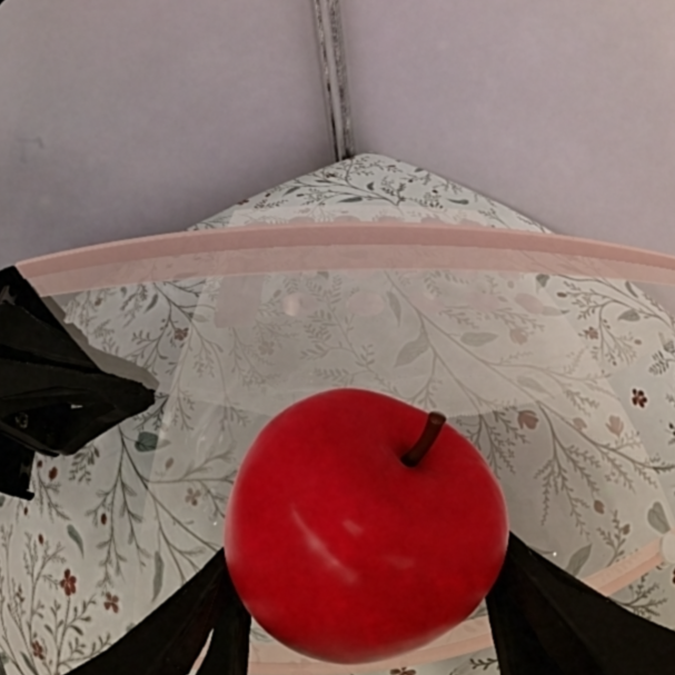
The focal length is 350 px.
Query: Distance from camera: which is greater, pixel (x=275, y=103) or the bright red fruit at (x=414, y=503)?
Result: It would be pixel (x=275, y=103).
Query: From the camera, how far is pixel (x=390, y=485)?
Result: About 6.2 centimetres.
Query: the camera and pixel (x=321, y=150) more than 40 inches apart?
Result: No.
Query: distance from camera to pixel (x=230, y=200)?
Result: Depth: 51.1 centimetres.
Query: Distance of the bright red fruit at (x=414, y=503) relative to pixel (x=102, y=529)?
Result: I'd say 24.7 centimetres.
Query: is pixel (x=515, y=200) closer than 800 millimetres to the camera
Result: Yes.
